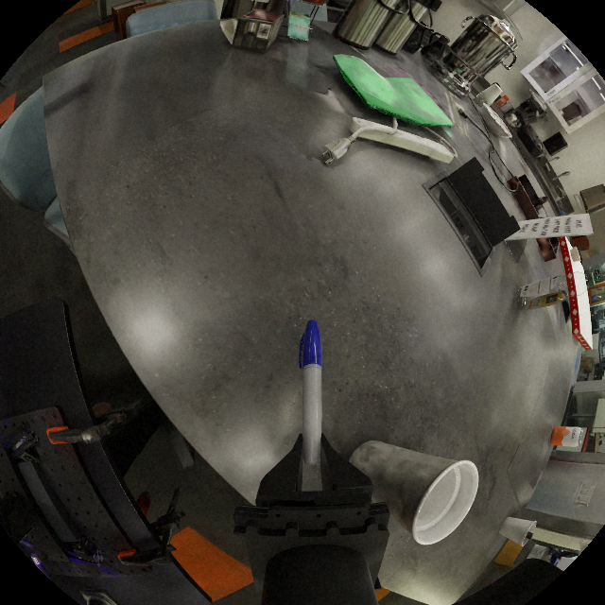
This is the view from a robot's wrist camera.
(1) How far to the left or right of where the gripper is pointing is the white cup at (440, 493)? Use a full sentence.
Solution: The left/right gap between the gripper fingers and the white cup at (440, 493) measures 5.6 in to the right.
(2) Looking at the wrist camera feed, what's the up/down separation between the white cup at (440, 493) and the gripper's pointing line? Use a full sentence.
Solution: In the wrist view, the vertical jog that puts the tool tip in line with the white cup at (440, 493) is 3.8 in down.
(3) how much further does the gripper need to advance to be level with the white cup at (440, 493)
Use a full sentence.
Solution: The approach-axis offset between the TCP and the white cup at (440, 493) is 0.5 in.
